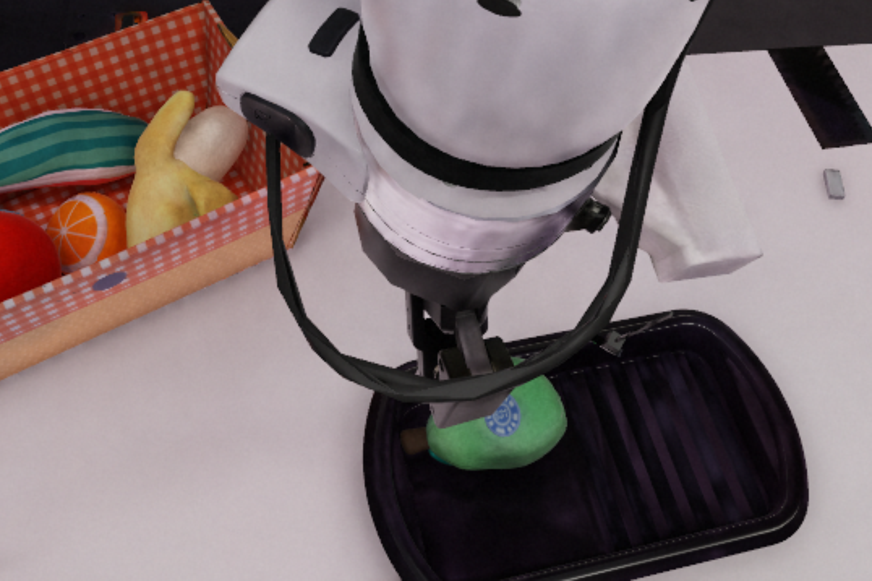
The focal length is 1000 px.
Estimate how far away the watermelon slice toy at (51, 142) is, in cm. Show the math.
Real span ≈ 5.1 cm
Opposite edges: (48, 110), (56, 186)
Span in pixels = √((56 - 48)² + (186 - 110)²) = 76 px
Distance from the camera = focal length · real span / span in pixels = 1000 · 5.1 / 76 = 67.1 cm
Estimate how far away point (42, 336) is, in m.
0.598
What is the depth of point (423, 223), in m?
0.310
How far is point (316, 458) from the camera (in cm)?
60.1
